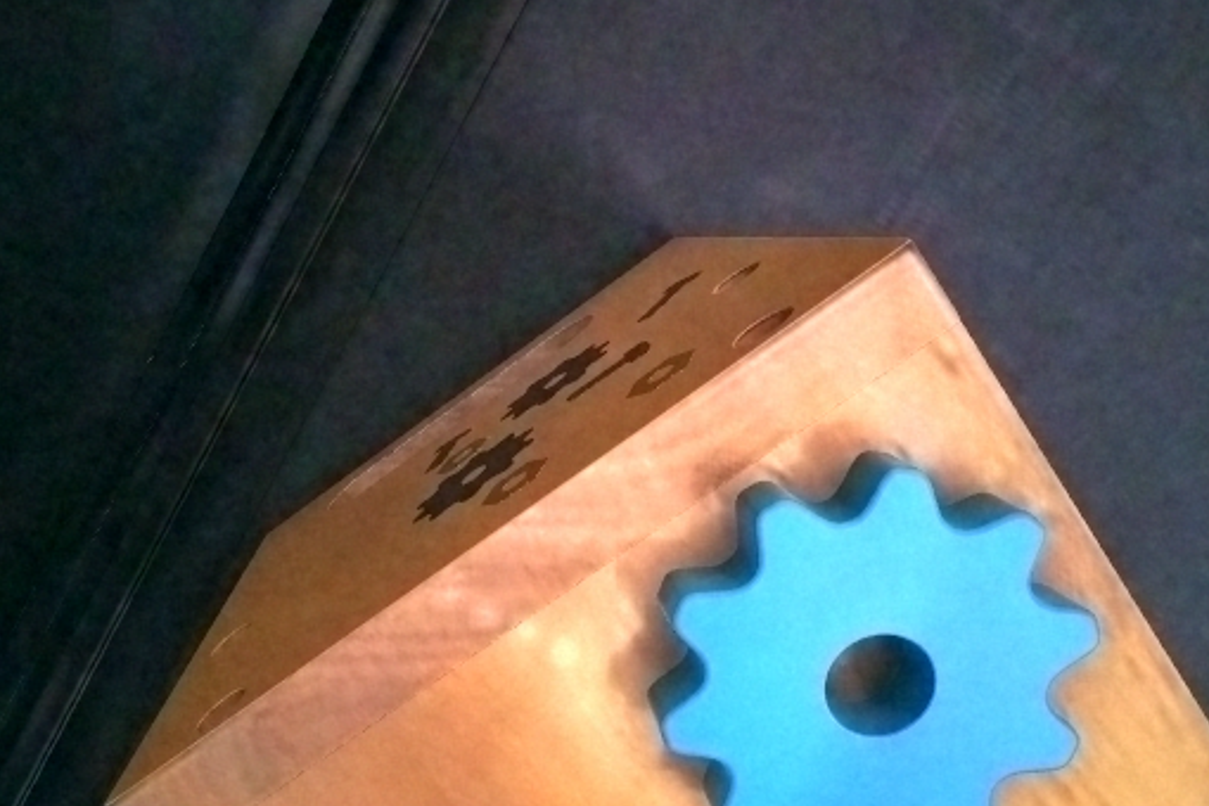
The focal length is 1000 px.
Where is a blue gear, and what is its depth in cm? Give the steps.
Pixel: (963, 743)
Opposite edges: (661, 587), (1076, 751)
Apparent span = √((1076 - 661)² + (751 - 587)²) = 446 px
Actual span ≈ 5.5 cm
Distance from the camera = focal length · actual span / apparent span = 1000 · 5.5 / 446 = 12.3 cm
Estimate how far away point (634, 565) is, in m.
0.128
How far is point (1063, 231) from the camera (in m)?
0.244
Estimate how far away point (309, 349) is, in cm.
25.0
